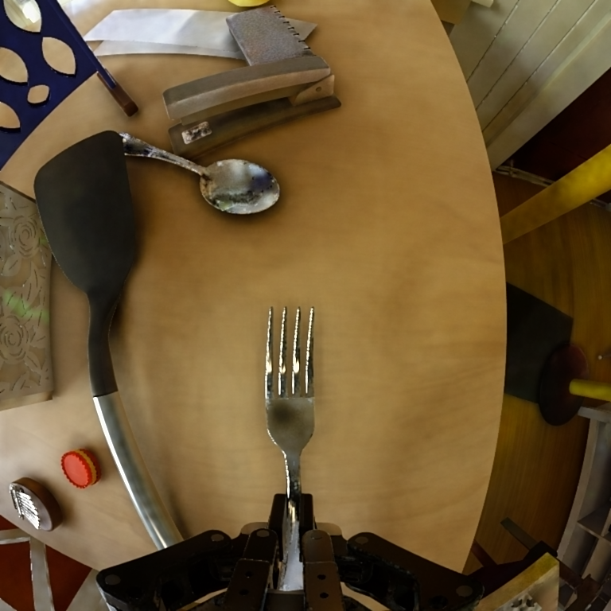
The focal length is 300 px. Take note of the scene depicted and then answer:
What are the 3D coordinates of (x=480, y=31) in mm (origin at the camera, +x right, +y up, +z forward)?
(408, 637, 407)

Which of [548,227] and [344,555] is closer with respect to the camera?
[344,555]

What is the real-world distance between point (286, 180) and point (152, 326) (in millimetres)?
138

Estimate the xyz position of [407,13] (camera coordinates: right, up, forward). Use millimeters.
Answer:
(122, 347, 225)

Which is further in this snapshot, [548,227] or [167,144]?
[548,227]

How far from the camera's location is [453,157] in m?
0.204

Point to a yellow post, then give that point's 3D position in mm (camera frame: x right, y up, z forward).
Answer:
(530, 212), at (475, 198, 494)

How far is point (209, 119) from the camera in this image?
7.92 inches

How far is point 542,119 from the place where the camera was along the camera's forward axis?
0.615 metres

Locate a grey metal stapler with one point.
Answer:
(204,103)

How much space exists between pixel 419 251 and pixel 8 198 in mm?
309

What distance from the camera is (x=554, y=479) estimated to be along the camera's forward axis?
0.877m

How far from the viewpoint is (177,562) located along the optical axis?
0.074 meters

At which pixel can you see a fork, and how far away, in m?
(293,415), 0.152 m

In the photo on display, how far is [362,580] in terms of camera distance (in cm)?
8.6

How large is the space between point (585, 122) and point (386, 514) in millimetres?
1245

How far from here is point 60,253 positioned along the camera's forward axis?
0.176m

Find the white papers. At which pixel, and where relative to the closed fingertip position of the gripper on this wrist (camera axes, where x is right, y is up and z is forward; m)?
(167, 26), offset (-0.154, 0.437, 0.076)

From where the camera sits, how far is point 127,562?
0.216 ft

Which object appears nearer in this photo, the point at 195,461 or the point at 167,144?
the point at 195,461

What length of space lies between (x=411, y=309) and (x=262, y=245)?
10.8cm

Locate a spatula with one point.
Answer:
[99,219]
